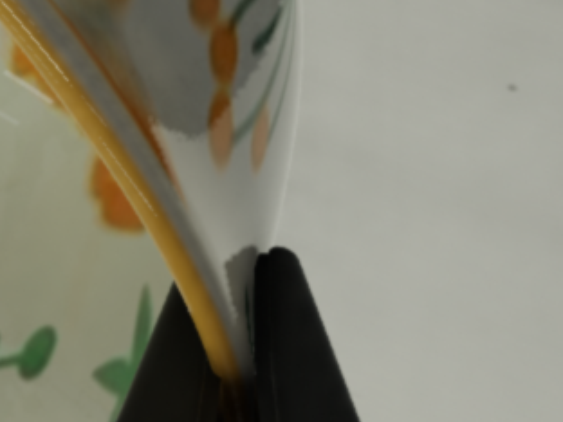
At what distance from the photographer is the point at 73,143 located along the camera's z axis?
14.6cm

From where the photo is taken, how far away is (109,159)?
0.209ft

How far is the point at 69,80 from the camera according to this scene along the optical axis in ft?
0.198

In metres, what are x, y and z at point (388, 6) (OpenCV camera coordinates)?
(0.027, -0.052, 0.320)

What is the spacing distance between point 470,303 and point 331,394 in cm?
33.7

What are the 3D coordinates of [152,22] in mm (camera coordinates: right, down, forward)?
(-7, -11, 71)

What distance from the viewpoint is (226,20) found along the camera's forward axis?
3.16 inches

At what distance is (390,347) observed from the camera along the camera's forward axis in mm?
450

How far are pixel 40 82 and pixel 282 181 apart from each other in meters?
0.061

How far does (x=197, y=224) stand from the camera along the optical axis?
2.73 inches

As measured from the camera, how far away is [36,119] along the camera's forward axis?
15.0cm

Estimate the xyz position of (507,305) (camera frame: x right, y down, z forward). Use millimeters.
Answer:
(71, 30, 398)

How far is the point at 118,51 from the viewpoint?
66mm

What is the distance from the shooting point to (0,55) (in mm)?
151
